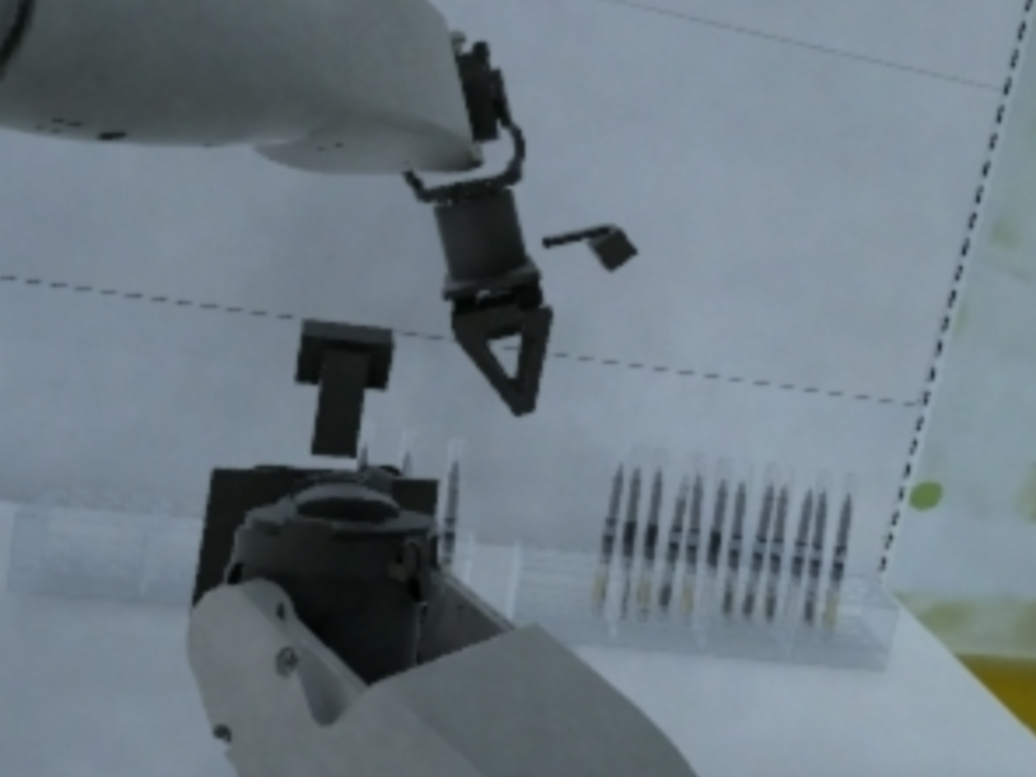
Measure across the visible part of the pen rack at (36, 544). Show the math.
Physical span: about 7.1 cm
Edges: (101, 597), (111, 490)
Span in pixels = sqrt((111 - 101)^2 + (597 - 490)^2) = 107 px
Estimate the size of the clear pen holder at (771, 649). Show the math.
Physical span: about 31.0 cm
Edges: (508, 585), (895, 628)
Span in pixels = sqrt((895 - 508)^2 + (628 - 585)^2) = 389 px
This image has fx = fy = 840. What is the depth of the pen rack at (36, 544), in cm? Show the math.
Distance from the camera = focal length * physical span / span in pixels = 840 * 7.1 / 107 = 55.7 cm
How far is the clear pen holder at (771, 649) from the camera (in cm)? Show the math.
Distance from the camera = focal length * physical span / span in pixels = 840 * 31.0 / 389 = 66.9 cm
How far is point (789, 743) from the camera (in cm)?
55.1
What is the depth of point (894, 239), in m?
0.773
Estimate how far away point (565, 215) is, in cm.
71.3
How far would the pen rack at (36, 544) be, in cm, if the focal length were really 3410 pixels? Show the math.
Distance from the camera = focal length * physical span / span in pixels = 3410 * 7.1 / 107 = 226.3 cm
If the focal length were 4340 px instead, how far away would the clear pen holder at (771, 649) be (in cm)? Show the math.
Distance from the camera = focal length * physical span / span in pixels = 4340 * 31.0 / 389 = 345.9 cm
